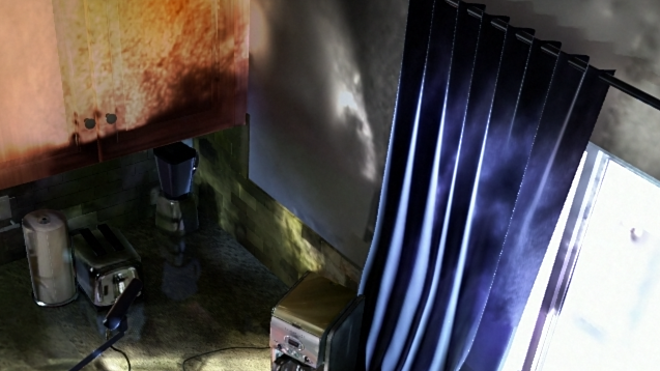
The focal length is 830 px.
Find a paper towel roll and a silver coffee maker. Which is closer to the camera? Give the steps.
Paper towel roll: pixel (48, 272), depth ≈ 251.6 cm
Silver coffee maker: pixel (298, 329), depth ≈ 221.0 cm
Depths: 221.0 < 251.6
Closer: silver coffee maker
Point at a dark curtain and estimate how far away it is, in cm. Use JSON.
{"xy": [507, 140], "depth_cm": 184.6}
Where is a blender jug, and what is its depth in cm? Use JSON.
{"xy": [175, 188], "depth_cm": 286.7}
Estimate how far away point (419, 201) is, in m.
2.13
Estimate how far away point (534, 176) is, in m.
1.81
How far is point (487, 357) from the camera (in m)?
2.09
